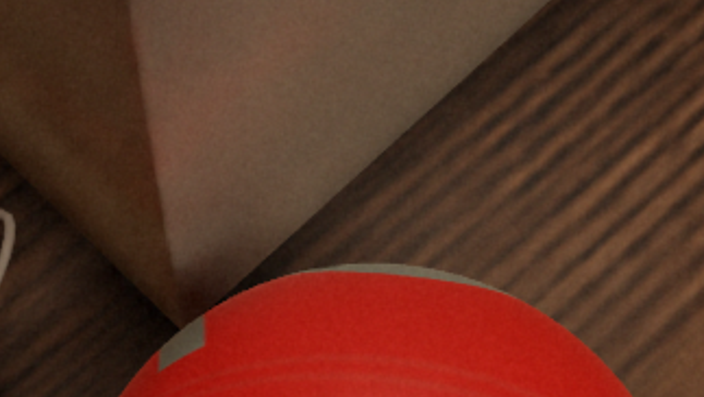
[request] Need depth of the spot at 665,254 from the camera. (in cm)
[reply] 18.9 centimetres
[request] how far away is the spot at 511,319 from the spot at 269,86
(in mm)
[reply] 34 millimetres
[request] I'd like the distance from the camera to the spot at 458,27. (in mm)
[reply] 180 millimetres
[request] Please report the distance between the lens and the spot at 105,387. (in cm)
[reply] 17.9 centimetres
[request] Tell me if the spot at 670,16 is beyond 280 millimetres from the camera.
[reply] no
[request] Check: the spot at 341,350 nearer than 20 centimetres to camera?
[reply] yes
